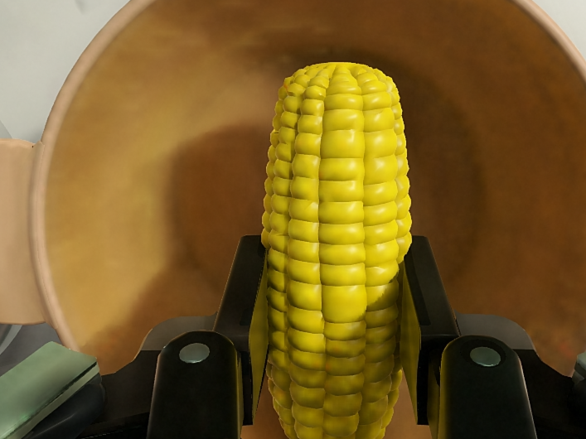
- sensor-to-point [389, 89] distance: 11.5 cm
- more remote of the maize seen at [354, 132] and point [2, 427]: the maize seen at [354, 132]
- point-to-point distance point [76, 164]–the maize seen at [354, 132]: 6.1 cm
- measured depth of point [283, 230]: 11.8 cm
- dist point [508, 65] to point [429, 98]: 2.7 cm
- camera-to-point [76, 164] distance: 13.1 cm
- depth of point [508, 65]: 13.2 cm
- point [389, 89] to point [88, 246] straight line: 7.7 cm
